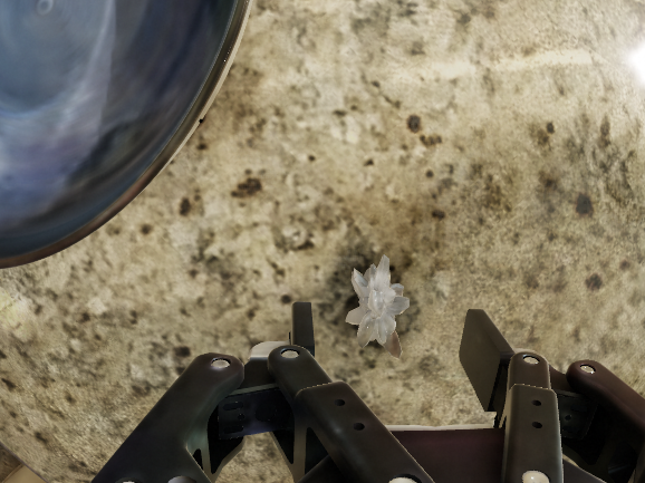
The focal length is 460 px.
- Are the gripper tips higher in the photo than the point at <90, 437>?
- yes
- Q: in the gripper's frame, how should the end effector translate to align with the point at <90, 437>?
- left: 15.3 cm, down: 8.9 cm
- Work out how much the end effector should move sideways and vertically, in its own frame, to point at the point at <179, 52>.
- left: 7.8 cm, up: 10.1 cm
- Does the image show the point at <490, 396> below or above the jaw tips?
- below
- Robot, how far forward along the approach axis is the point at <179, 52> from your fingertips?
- 1.5 cm
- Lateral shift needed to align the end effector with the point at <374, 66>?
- left: 0.4 cm
